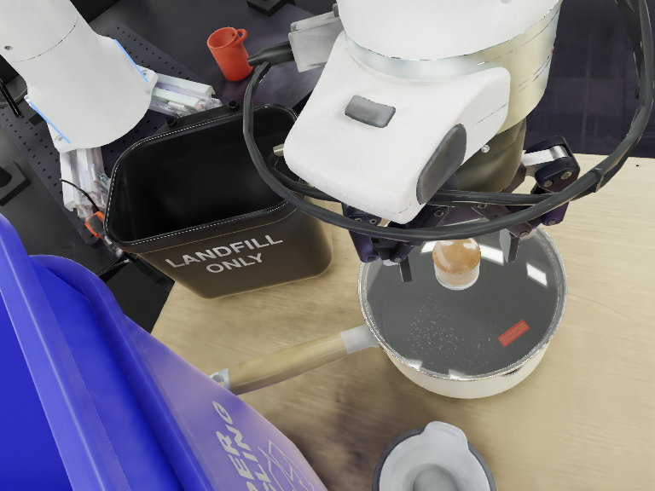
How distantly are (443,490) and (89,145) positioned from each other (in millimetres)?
637

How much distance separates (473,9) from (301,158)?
83 millimetres

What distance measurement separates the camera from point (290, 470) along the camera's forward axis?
0.979 feet

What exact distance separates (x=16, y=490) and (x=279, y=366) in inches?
7.59

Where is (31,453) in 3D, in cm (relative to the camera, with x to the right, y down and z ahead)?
(-18.6, 13.1, 29.3)

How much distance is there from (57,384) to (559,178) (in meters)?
0.268

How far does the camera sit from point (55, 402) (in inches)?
4.42

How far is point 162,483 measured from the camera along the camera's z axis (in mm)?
139

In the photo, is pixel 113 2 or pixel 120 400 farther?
pixel 113 2

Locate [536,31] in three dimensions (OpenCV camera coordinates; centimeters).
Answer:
(7.6, -7.7, 16.9)

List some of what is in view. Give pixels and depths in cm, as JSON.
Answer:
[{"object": "orange cup", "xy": [234, 66], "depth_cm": 75.1}, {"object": "gray cup", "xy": [375, 484], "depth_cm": 33.9}]

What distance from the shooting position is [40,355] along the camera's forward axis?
0.394 ft

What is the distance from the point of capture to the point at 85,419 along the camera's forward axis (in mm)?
111

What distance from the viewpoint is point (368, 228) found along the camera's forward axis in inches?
7.56

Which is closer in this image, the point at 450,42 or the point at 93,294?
the point at 450,42

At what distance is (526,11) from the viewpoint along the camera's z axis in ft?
0.523

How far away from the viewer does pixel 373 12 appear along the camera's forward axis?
168mm

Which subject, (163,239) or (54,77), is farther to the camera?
(54,77)
